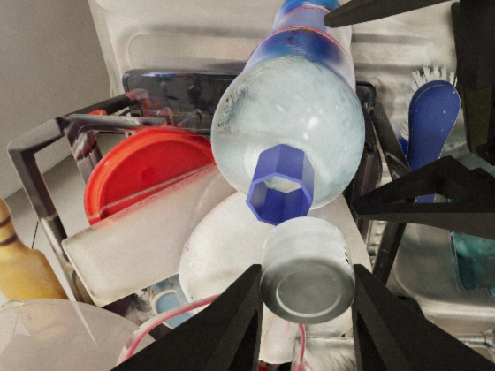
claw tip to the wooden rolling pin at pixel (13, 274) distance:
29.9 cm
